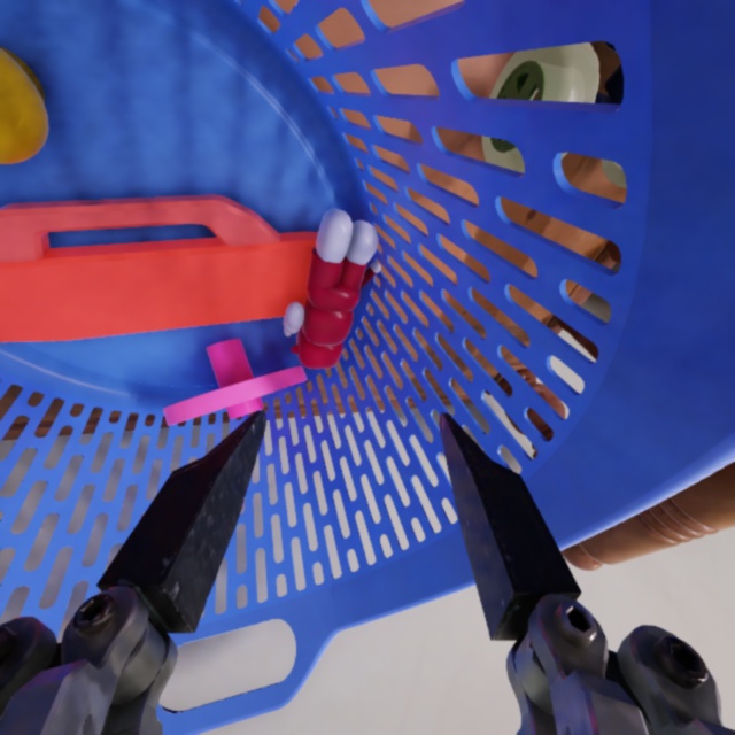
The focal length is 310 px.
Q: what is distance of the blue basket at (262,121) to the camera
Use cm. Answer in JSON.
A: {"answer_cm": 21.2}
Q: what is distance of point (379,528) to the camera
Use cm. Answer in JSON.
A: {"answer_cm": 27.4}
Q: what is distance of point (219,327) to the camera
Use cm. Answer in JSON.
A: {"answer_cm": 32.5}
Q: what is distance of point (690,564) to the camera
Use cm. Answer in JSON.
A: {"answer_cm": 46.4}
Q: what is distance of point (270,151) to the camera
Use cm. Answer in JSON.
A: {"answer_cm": 22.5}
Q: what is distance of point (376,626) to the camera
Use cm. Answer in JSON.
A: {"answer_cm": 34.7}
